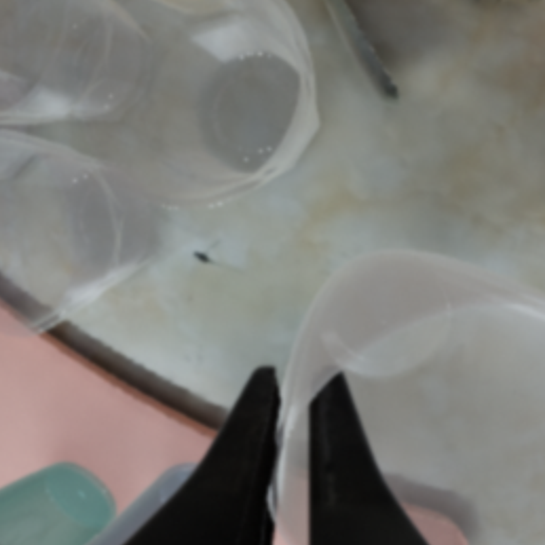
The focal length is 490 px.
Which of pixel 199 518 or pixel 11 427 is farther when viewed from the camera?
pixel 11 427

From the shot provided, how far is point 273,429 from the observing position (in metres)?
0.09

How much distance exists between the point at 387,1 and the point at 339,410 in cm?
20.2

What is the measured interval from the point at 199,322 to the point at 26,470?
0.20 m

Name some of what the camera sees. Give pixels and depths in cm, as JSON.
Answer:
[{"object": "clear glass", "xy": [222, 77], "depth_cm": 22.2}]

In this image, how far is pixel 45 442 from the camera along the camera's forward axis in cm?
30.6

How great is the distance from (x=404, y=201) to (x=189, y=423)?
164mm

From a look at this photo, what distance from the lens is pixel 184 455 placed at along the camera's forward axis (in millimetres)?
278

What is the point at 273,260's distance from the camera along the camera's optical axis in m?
0.24

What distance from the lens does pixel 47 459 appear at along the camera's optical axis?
0.31 meters

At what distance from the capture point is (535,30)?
0.627ft

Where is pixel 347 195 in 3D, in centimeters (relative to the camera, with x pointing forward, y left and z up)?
(23.0, -3.6, 3.7)

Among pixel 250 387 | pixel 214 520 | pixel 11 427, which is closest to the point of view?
pixel 214 520

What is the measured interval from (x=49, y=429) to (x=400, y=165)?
0.916 ft

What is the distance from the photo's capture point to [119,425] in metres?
0.28

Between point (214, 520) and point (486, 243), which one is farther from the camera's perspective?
point (486, 243)

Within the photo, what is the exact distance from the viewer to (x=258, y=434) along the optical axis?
80 millimetres

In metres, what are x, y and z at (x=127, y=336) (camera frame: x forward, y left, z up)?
(0.274, 0.082, -0.040)
